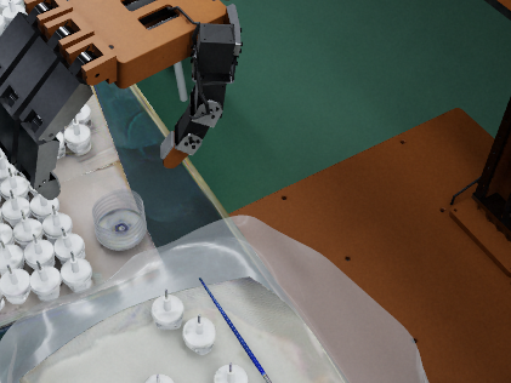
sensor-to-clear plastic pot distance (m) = 0.966
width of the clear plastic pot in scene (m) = 0.061
